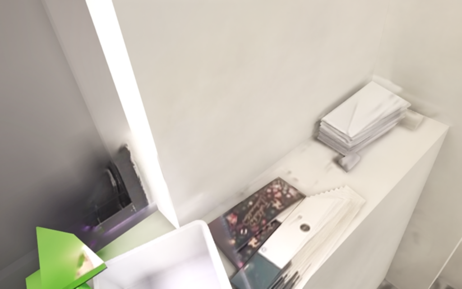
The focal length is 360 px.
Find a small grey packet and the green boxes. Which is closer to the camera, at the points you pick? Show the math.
Small grey packet: at (348, 160), depth ≈ 94.4 cm
Green boxes: at (69, 254), depth ≈ 66.1 cm
Depths: 66.1 < 94.4
Closer: green boxes
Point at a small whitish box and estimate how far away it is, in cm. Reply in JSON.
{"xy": [413, 122], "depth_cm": 102.6}
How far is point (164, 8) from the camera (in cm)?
52.1
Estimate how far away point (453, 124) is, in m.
1.019
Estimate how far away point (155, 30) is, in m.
0.529
